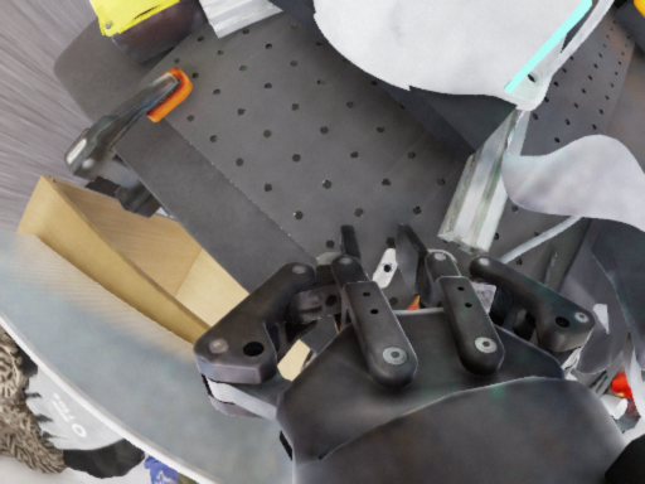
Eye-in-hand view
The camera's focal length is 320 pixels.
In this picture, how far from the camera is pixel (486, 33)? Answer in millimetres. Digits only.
109
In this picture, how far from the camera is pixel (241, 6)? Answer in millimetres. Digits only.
179
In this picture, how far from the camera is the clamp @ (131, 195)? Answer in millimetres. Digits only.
245
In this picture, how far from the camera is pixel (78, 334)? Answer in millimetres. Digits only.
156
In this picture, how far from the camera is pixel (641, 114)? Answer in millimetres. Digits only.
212
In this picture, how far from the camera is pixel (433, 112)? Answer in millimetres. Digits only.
155
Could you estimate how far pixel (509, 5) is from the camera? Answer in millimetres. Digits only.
91
